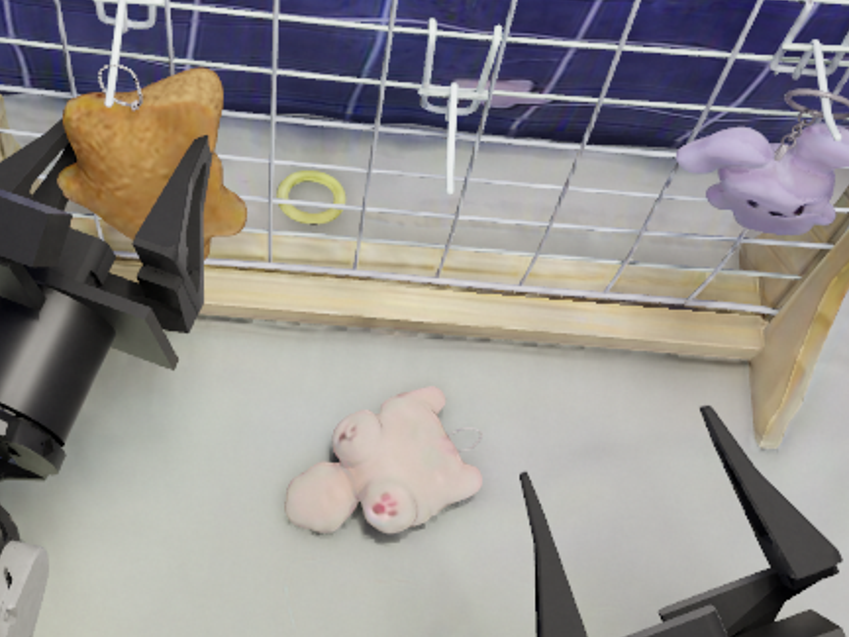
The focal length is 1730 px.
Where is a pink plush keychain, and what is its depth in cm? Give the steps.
Position in the image: (408, 443)
Opposite edges: (358, 411), (407, 528)
Apparent span = sqrt((407 - 358)**2 + (528 - 411)**2) = 127 px
Physical span ~ 7.0 cm
Depth = focal length * physical span / apparent span = 1730 * 7.0 / 127 = 95.4 cm
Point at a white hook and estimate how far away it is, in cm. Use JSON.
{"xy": [114, 59], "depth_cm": 74.5}
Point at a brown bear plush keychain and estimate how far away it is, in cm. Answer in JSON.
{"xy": [130, 167], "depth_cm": 78.7}
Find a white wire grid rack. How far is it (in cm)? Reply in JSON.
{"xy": [802, 273], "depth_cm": 96.5}
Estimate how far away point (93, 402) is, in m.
1.03
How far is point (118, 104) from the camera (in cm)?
78.8
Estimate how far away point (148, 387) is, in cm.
104.0
